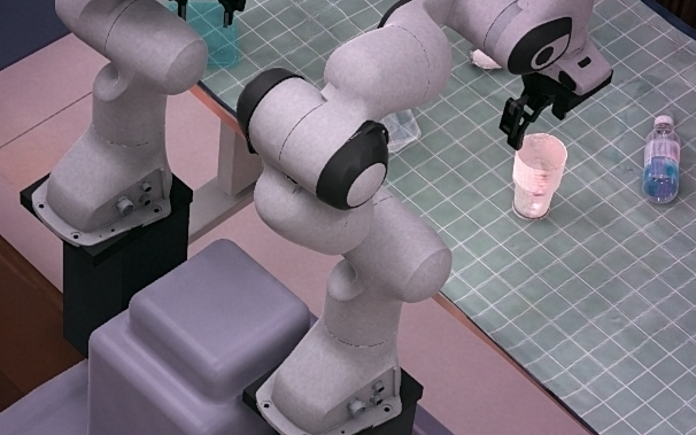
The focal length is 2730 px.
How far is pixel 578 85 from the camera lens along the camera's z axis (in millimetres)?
3745

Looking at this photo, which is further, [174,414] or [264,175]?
[174,414]

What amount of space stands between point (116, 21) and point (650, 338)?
93.7 centimetres

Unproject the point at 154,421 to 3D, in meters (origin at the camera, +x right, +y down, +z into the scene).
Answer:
(-0.289, 0.305, 4.072)

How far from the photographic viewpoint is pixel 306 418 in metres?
3.896

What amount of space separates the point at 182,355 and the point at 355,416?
29.0 centimetres

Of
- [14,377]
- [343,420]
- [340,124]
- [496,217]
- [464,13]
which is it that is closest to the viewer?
[340,124]

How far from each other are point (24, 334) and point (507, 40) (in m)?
1.359

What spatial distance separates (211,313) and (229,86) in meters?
0.491

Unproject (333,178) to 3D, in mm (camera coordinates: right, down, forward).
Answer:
(-18, -48, 3379)

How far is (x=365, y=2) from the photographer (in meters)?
4.528

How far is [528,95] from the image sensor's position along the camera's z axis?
383.5 centimetres

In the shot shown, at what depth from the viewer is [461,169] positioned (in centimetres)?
430.5

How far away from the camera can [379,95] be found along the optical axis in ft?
11.206

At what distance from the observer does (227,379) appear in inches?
157.15

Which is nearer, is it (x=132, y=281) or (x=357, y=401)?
(x=357, y=401)

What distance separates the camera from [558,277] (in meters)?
4.177
